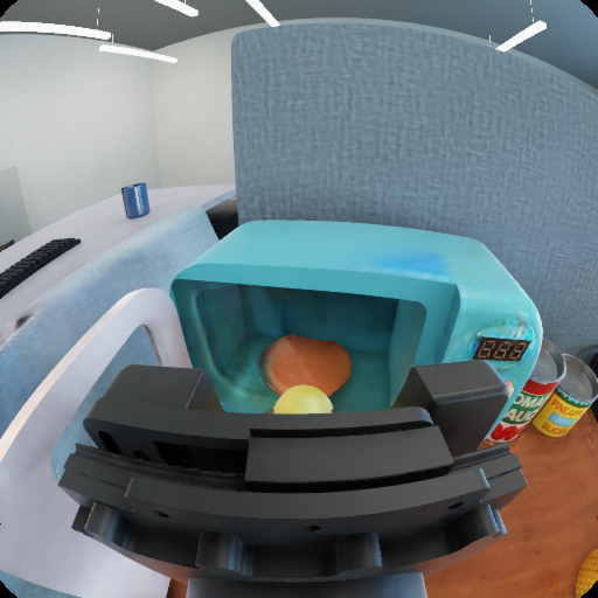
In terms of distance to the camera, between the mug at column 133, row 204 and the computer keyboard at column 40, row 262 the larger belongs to the mug.
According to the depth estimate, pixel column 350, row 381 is 23.2 centimetres from the camera.
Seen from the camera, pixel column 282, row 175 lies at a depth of 21.3 centimetres.
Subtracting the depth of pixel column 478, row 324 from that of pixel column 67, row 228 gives 61.9 centimetres.
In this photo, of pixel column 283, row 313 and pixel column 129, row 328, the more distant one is pixel column 283, row 313.
